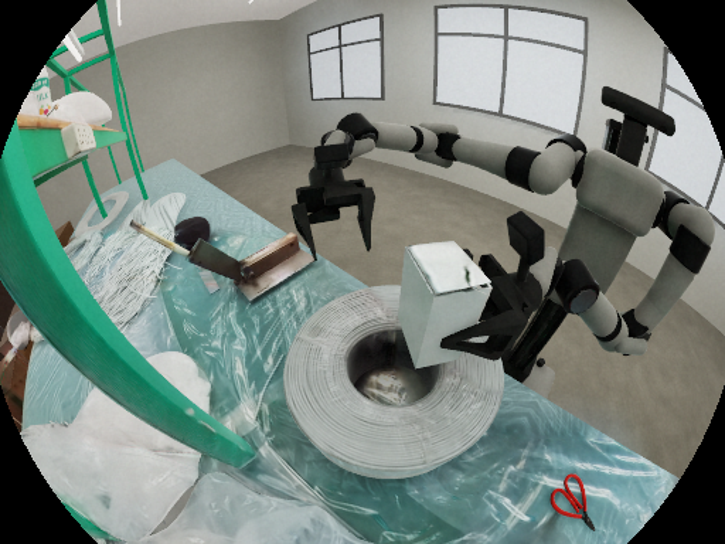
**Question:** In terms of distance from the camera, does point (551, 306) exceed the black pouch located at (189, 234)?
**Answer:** No.

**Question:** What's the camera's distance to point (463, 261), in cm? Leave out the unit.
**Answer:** 23.6

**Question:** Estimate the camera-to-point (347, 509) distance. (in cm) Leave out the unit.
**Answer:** 27.5

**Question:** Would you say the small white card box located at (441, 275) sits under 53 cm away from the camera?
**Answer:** Yes.

